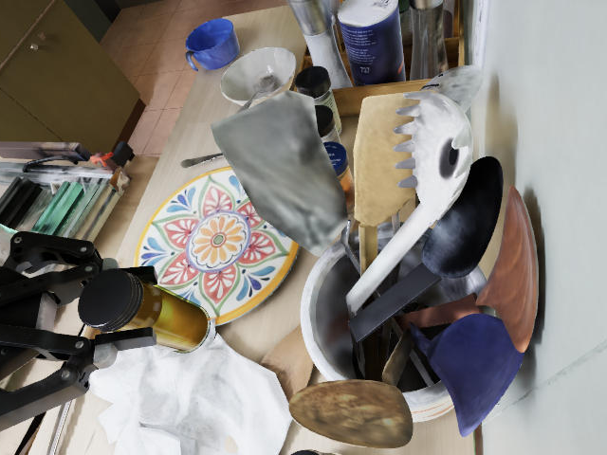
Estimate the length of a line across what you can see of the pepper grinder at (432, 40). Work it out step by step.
Actual span ≈ 4.6 cm
Edges: (412, 40), (444, 40)
Span in the image = 444 - 412 = 32 px
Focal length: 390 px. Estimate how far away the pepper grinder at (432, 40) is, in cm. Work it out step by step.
Distance = focal length * actual span / span in the image = 390 * 4.6 / 32 = 56.1 cm
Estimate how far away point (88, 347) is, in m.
0.26
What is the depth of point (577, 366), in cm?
11.3
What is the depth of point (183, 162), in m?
0.69
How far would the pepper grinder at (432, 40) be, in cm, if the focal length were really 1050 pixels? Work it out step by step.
Distance = focal length * actual span / span in the image = 1050 * 4.6 / 32 = 150.9 cm
